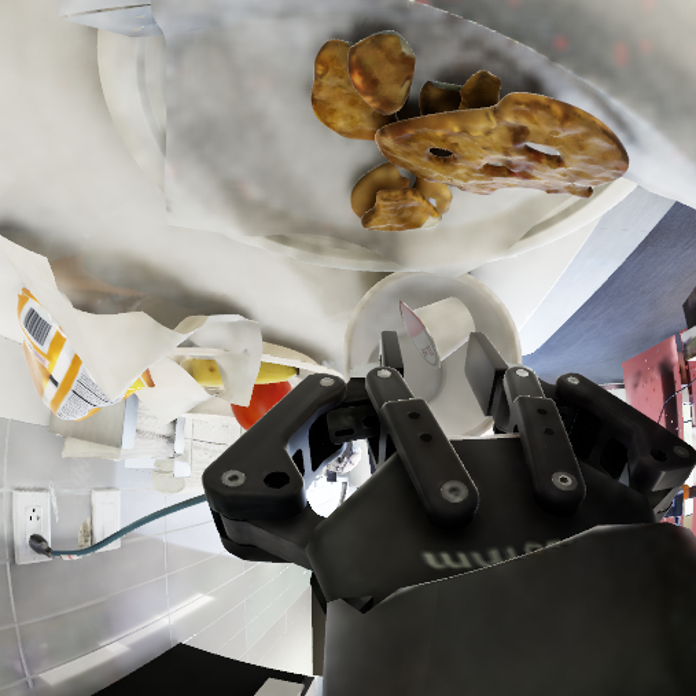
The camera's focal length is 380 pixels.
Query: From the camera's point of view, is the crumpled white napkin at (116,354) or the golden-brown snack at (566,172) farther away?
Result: crumpled white napkin
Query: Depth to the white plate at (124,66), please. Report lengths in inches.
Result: 2.2
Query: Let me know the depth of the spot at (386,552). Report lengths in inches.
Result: 2.5
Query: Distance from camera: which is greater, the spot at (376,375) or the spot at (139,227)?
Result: spot at (139,227)
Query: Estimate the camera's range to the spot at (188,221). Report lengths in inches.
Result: 4.6
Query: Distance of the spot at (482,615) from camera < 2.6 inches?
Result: yes
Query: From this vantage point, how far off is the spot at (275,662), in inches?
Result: 44.6
